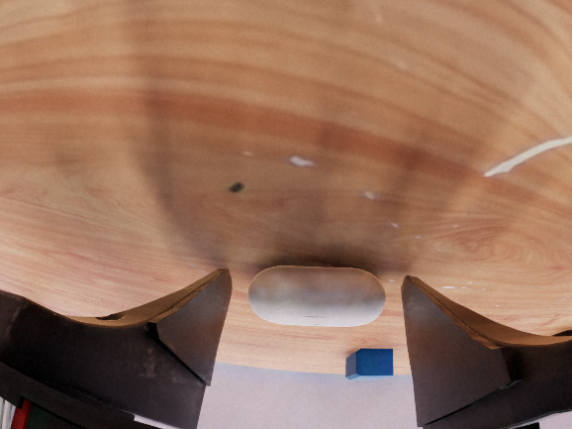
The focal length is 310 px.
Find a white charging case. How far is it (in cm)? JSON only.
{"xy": [351, 285], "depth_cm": 13.4}
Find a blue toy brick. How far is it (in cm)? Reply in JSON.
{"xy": [357, 369], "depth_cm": 31.7}
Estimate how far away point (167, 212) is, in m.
0.115
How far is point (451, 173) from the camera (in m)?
0.089
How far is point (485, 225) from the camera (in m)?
0.111
